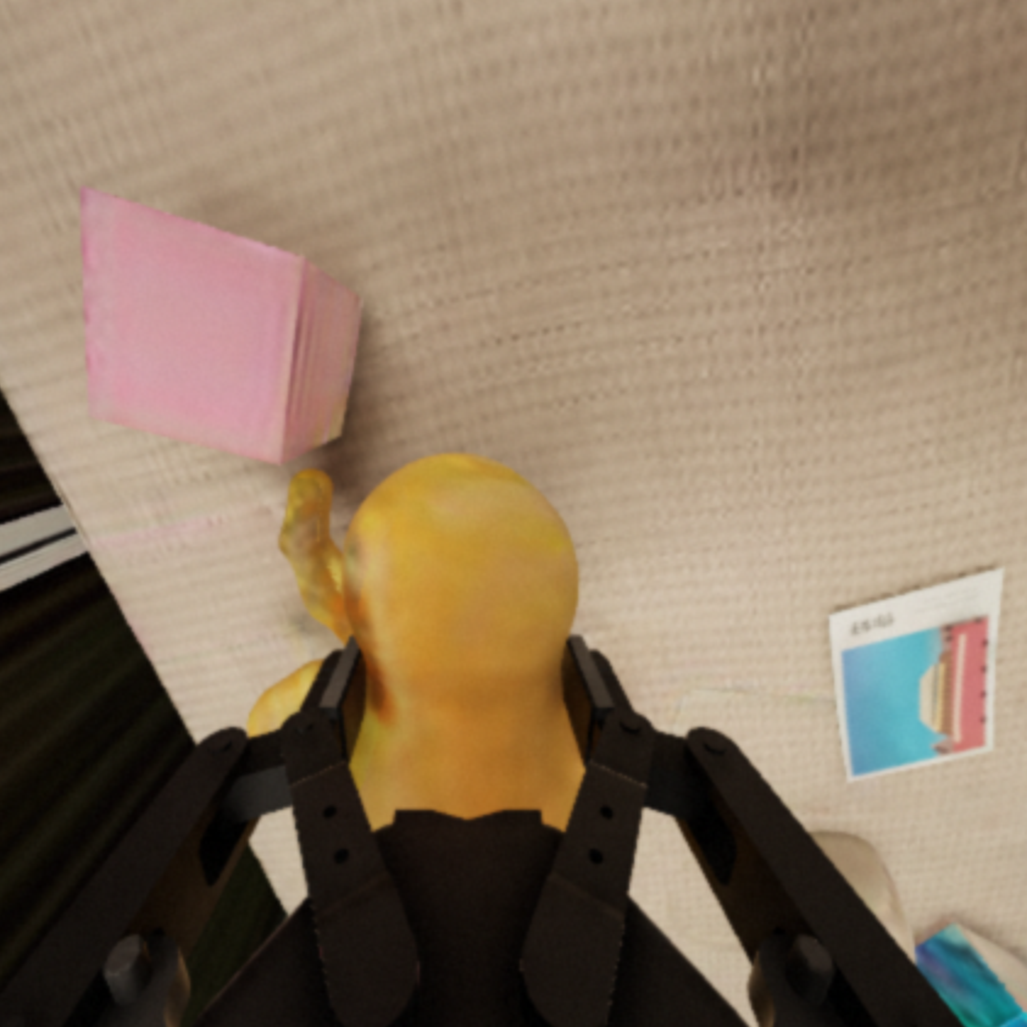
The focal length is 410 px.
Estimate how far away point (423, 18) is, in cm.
16.7
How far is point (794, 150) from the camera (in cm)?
17.7
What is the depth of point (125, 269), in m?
0.13
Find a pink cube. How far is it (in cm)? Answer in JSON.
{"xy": [174, 340], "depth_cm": 13.8}
